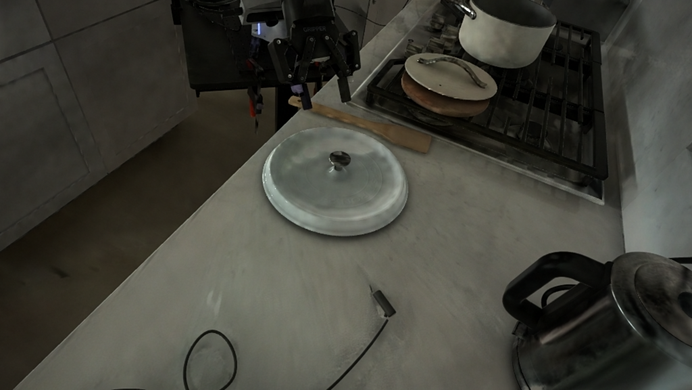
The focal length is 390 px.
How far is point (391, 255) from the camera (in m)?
0.57
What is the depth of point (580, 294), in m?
0.39
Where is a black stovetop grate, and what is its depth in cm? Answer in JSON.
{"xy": [547, 104], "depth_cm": 83.7}
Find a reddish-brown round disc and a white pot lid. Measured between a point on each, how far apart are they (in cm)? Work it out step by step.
Reddish-brown round disc: pixel (447, 103), depth ≈ 75.9 cm
White pot lid: pixel (458, 82), depth ≈ 80.6 cm
Offset in the image plane ≈ 6.6 cm
Depth offset = 80.6 - 75.9 = 4.7 cm
Distance = sqrt(offset in the image plane^2 + depth offset^2) = sqrt(6.6^2 + 4.7^2) = 8.1 cm
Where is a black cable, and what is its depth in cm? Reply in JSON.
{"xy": [236, 360], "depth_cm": 43.6}
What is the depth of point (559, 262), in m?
0.38
